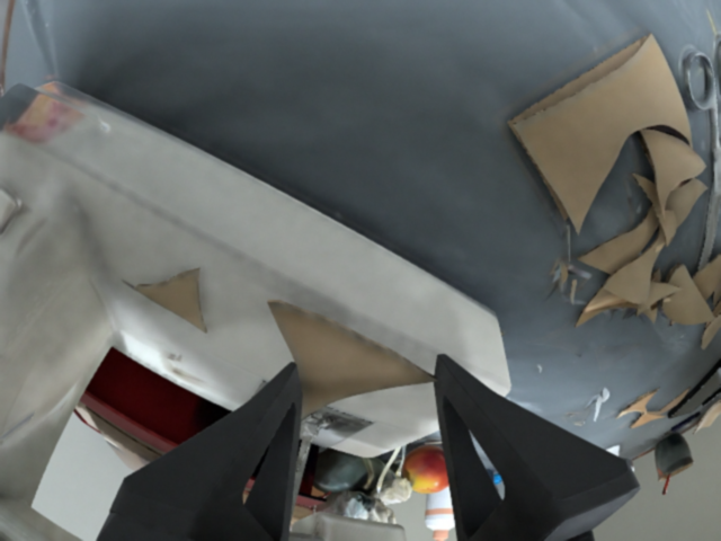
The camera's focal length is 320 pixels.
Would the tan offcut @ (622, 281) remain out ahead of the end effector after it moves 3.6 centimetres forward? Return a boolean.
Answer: true
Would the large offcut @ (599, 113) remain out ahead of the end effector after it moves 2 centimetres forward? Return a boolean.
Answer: true
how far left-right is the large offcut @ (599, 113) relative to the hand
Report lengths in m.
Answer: right 0.112 metres
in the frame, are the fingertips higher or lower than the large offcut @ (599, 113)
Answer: lower
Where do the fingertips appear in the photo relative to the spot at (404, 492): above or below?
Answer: above
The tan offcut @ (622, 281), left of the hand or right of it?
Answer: right
